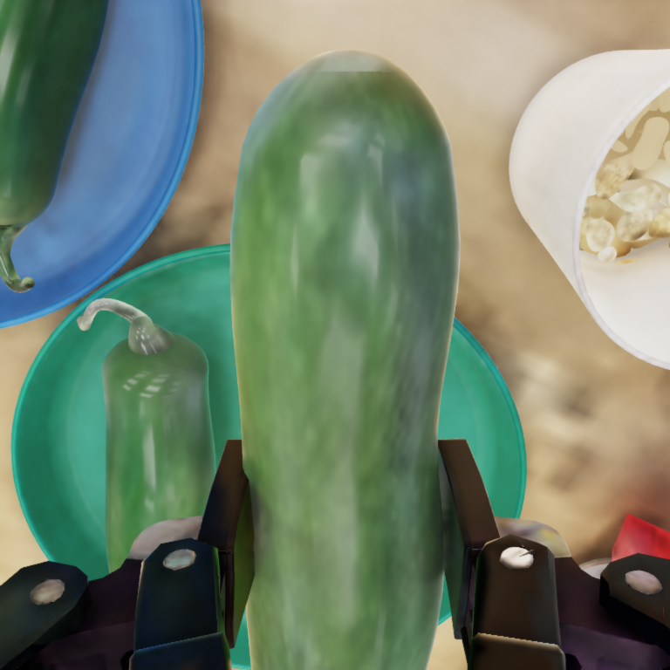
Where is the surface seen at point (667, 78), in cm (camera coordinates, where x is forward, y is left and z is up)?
(13.8, -6.6, 5.1)

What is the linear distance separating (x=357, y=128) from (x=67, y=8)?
0.405 ft

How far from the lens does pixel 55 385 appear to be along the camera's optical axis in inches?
9.96

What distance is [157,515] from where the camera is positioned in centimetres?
23.4

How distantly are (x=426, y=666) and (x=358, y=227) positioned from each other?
9.7 cm

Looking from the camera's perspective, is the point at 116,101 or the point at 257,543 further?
the point at 116,101

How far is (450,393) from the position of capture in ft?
0.85

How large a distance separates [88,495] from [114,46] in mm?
169

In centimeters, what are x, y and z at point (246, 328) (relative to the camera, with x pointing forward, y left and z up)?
(12.1, 1.5, 0.1)

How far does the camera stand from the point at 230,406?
10.27 inches

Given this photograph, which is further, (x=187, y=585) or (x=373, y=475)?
(x=373, y=475)

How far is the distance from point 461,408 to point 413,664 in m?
0.13

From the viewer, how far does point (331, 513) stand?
12.5 cm

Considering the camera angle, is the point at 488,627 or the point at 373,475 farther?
the point at 373,475

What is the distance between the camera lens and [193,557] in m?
0.11

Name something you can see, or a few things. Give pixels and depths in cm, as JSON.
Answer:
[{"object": "large green vegetable", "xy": [311, 387], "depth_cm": 11.6}]

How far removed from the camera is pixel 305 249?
0.354 feet

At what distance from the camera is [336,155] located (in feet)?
0.34
